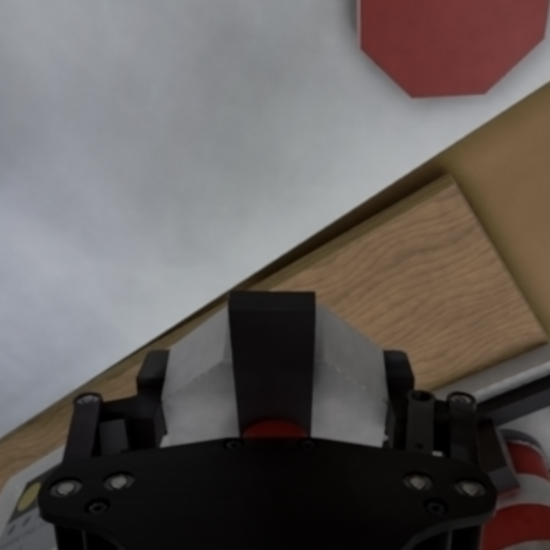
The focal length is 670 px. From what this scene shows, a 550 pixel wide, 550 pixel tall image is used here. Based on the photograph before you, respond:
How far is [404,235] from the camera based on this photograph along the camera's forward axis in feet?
0.990

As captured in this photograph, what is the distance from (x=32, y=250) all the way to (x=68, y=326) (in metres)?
0.041

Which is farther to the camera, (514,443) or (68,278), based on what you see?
(514,443)

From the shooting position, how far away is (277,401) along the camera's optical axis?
173 mm

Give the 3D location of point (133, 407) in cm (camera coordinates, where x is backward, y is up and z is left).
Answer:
(-17.5, -3.5, 3.7)

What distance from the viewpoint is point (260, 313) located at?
0.151 m

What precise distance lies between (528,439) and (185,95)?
255 mm

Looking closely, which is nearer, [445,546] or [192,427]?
[445,546]

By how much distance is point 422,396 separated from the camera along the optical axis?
0.575ft

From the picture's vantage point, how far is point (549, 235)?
31.8cm

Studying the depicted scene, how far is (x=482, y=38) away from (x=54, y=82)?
0.491 ft

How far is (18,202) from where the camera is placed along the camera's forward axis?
0.273 meters

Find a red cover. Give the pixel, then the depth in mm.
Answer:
[431, 34], 215 mm

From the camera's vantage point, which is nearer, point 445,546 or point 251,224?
point 445,546

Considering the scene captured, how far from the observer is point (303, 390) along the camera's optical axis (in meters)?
0.170

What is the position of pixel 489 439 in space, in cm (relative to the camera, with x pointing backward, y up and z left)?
(-32.6, -8.1, -10.6)

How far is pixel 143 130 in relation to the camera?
254 mm

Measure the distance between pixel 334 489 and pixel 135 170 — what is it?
0.556ft
